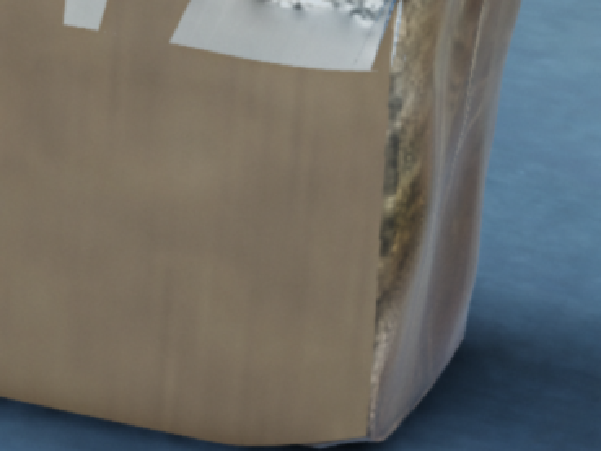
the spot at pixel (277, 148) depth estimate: 86.3 cm
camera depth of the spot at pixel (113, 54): 86.6 cm
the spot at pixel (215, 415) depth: 90.2 cm
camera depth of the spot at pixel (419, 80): 85.4 cm
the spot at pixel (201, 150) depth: 87.1 cm
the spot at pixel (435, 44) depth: 85.6 cm
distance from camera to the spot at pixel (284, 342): 88.6 cm
